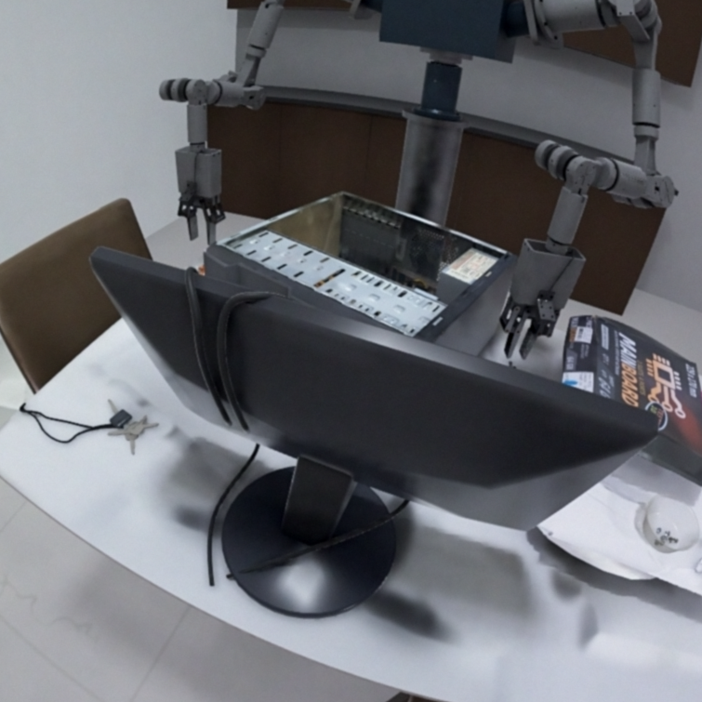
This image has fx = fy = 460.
> Can you see whether the surface at (355,210) or the open computer case @ (475,301) is farther from the camera?
surface at (355,210)
> What's the range from the camera to the translucent plastic tub @ (671,507) (inches)? Number only.
20.3
> Please tell me the depth of the surface at (635,164) as seen from the camera. I need it in inches. Number only.
27.6
> Which one is closer to the lens, the black monitor @ (379,394) or the surface at (475,576), in this image?
black monitor @ (379,394)
> Could you estimate how far the surface at (544,443) is from the camera (inches)? Number only.
10.9
> Which one is closer up, the surface at (594,483) or the surface at (564,447)?
surface at (564,447)
> dist the black monitor @ (379,394) to the surface at (635,164) (inches)? Number only.
30.0
